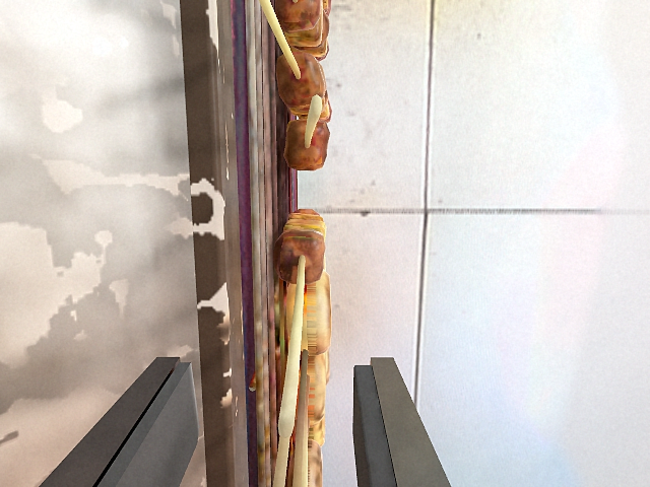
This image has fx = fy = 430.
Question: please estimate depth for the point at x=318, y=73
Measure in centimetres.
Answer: 19.4 cm from the camera.

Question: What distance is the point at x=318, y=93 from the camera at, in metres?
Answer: That's 0.196 m.

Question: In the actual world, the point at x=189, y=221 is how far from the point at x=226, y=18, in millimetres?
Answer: approx 71 mm

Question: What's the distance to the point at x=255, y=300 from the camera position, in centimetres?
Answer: That's 14.9 cm.

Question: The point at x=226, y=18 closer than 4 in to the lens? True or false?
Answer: false

